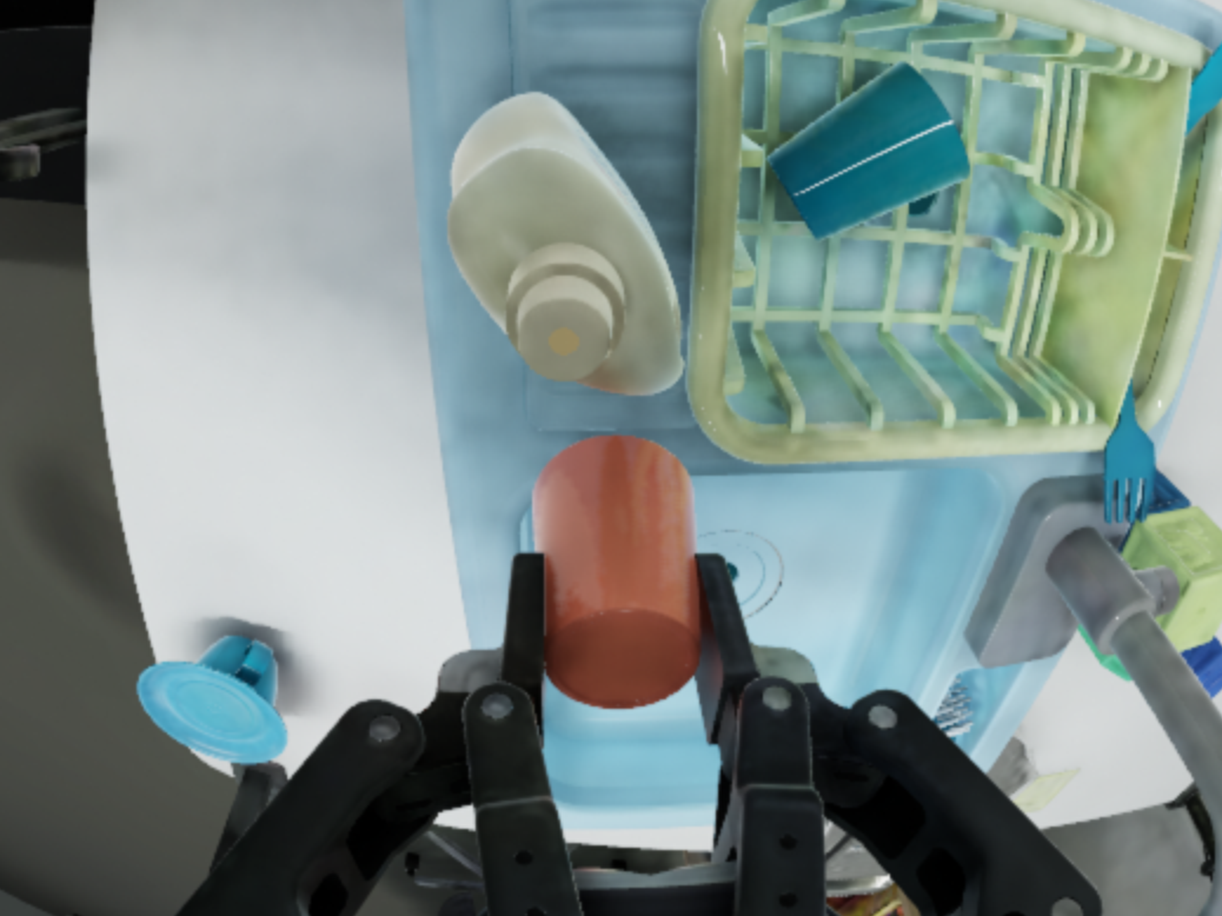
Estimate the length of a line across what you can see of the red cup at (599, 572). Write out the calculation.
True size: about 3.1 cm
Endpoints: (544, 575), (696, 569)
Size in the image = sqrt((696 - 544)^2 + (575 - 569)^2) = 152 px
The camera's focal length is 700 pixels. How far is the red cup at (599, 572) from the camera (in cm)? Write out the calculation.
Distance = focal length * true size / size in the image = 700 * 3.1 / 152 = 14.3 cm
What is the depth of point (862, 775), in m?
0.101
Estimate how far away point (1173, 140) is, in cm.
14.0
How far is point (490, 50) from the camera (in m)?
0.148
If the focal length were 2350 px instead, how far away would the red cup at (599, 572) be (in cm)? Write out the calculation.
Distance = focal length * true size / size in the image = 2350 * 3.1 / 152 = 47.9 cm
